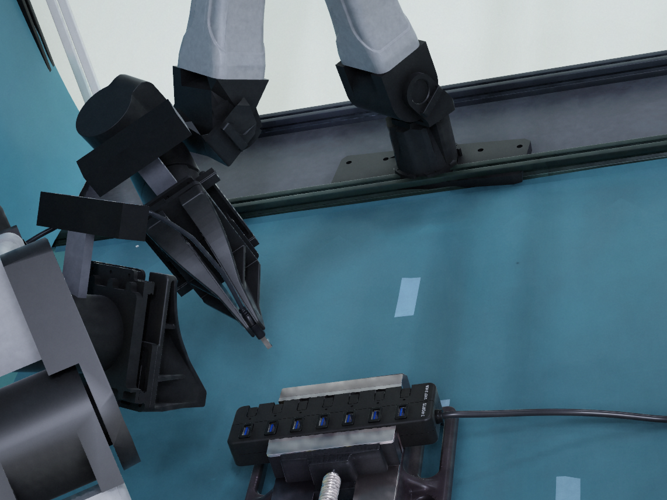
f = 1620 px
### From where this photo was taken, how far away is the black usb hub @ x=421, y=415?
roughly 1.22 meters

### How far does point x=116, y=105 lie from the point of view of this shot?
roughly 1.35 meters

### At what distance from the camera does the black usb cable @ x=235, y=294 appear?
roughly 1.29 meters

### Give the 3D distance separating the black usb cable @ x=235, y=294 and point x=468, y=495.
roughly 0.25 meters

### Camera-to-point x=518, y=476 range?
roughly 1.22 meters

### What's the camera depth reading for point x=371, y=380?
roughly 1.27 meters

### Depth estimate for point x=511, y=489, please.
roughly 1.21 meters

